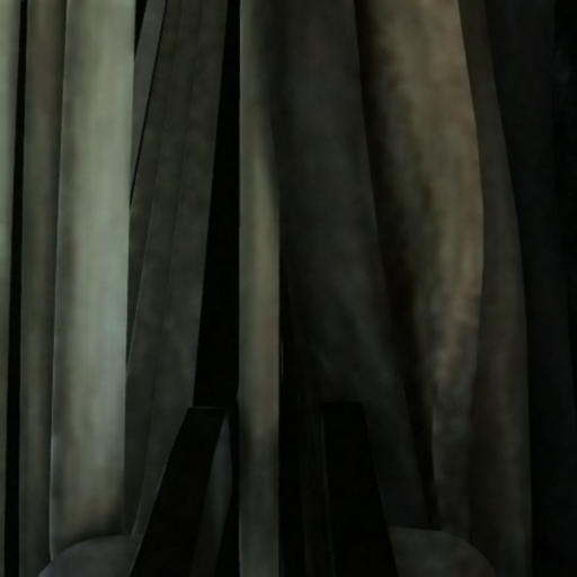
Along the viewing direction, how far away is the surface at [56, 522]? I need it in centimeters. Approximately 6.4 centimeters.
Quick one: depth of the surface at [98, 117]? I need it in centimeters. I'd say 6.7 centimeters.
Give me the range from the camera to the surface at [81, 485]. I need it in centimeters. 6.4 centimeters.
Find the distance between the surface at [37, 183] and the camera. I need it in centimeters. It's 7.3 centimeters away.
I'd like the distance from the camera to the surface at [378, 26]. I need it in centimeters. 7.1 centimeters, roughly.
